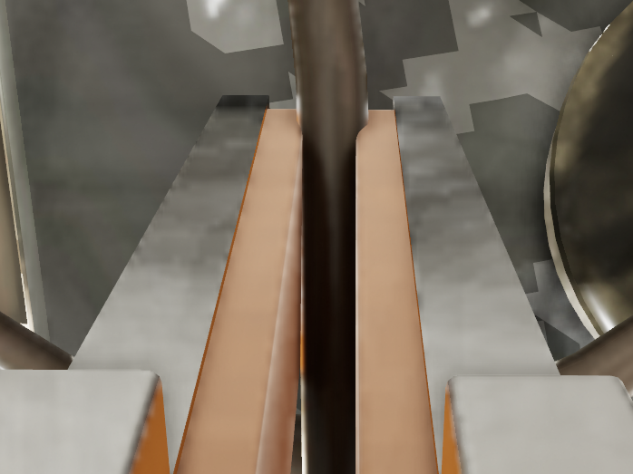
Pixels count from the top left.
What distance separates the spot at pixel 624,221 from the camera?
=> 14.3 cm
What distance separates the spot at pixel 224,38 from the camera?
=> 17.0 cm
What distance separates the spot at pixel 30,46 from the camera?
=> 16.9 cm
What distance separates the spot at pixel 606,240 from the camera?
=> 14.3 cm
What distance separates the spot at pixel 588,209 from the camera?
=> 14.4 cm
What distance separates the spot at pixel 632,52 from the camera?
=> 14.6 cm
